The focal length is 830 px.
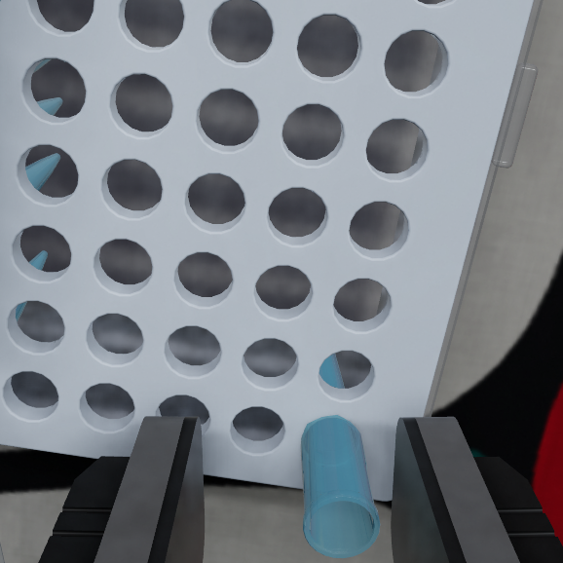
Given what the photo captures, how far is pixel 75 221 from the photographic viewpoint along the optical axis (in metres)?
0.106

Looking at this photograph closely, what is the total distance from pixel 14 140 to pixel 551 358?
0.124 meters

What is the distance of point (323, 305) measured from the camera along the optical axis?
0.110 m

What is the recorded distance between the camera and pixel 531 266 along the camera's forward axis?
0.564 feet

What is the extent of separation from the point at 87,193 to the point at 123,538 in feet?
0.145

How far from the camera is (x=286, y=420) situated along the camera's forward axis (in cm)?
11.6

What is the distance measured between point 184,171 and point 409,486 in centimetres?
4.7

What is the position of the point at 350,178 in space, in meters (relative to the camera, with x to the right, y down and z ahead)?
(0.009, -0.013, 0.104)

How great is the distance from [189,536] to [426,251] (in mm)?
46

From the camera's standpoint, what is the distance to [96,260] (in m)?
0.110

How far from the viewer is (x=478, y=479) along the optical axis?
0.090 m

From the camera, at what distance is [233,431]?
0.119 metres

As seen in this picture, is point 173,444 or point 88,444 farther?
point 88,444

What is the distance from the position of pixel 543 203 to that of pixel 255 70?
8.8cm

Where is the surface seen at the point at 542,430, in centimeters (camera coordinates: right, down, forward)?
(5.8, 3.3, 18.6)

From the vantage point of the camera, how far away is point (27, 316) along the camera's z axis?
16.2 cm

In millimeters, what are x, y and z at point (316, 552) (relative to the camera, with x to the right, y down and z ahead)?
(8, 64, 197)

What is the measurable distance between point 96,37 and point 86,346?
4.0 centimetres

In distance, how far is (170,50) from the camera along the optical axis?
9.9 centimetres
